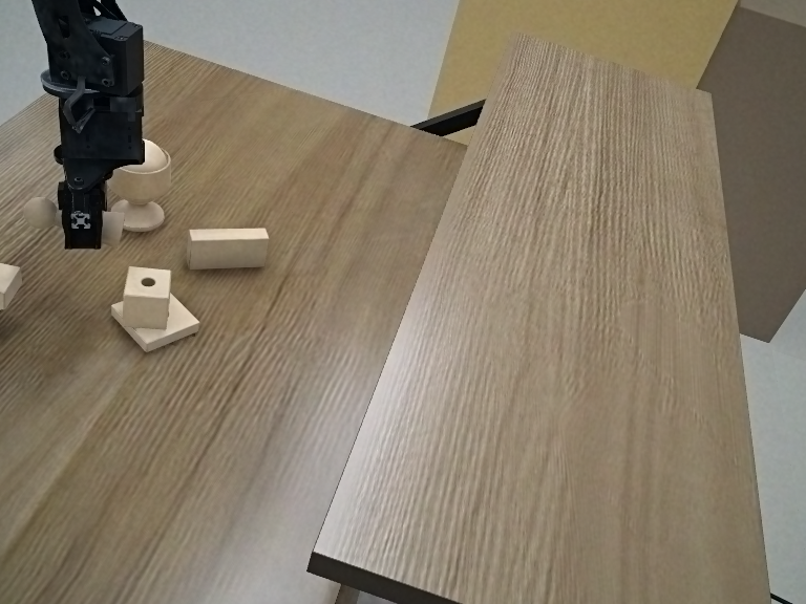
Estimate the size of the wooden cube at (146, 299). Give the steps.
True span ≈ 4.2 cm
Opposite edges: (144, 328), (149, 268)
Span in pixels = √((149 - 144)² + (328 - 268)²) = 60 px
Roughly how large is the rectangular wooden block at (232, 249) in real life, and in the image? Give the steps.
True span ≈ 6.2 cm
Opposite edges: (186, 249), (267, 249)
Span in pixels = 267 - 186 = 81 px
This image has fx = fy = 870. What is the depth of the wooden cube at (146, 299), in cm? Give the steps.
Depth = focal length · true span / span in pixels = 870 · 4.2 / 60 = 60.9 cm
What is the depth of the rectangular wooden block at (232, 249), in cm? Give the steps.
Depth = focal length · true span / span in pixels = 870 · 6.2 / 81 = 66.6 cm
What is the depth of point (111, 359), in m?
0.586
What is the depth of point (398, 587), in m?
0.354
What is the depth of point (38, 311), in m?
0.604
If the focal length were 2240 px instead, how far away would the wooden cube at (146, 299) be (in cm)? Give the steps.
Depth = focal length · true span / span in pixels = 2240 · 4.2 / 60 = 156.8 cm
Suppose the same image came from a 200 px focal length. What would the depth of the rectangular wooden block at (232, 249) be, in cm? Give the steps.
Depth = focal length · true span / span in pixels = 200 · 6.2 / 81 = 15.3 cm
